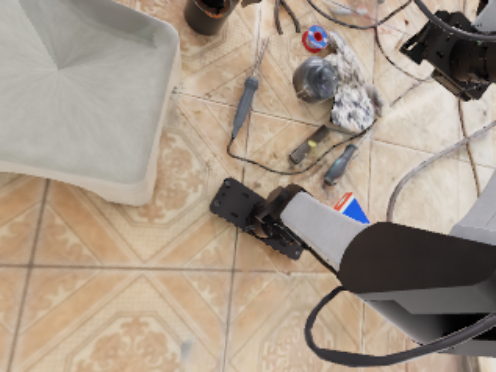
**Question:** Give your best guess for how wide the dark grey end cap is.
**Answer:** Maybe 9.7cm.

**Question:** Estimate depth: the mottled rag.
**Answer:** The mottled rag sits about 72.0cm away.

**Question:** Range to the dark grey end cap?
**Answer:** Somewhere near 65.5cm.

